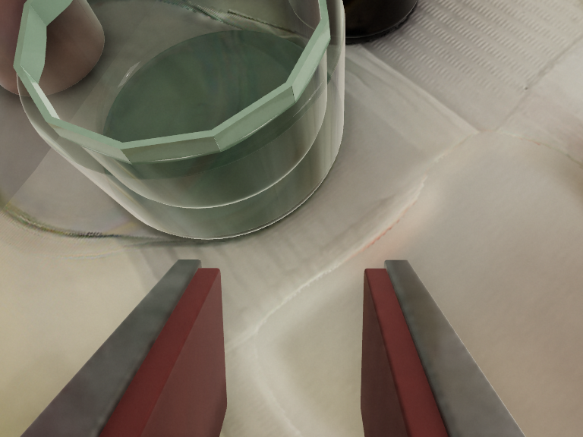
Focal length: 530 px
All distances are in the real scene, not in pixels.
Measured point to point, point (232, 435) and point (431, 209) are 71 millimetres apart.
As for point (509, 376) and point (362, 193), the farther away is point (362, 193).
Point (77, 414) sits 42 millimetres from the camera.
The estimated depth of point (303, 70) from the camera is 101 millimetres.
From the viewpoint of this photo, point (232, 435) is 116 millimetres away.
In this image, the depth of point (431, 209) is roughly 131 millimetres.
The camera depth at point (306, 256) is 131 millimetres.
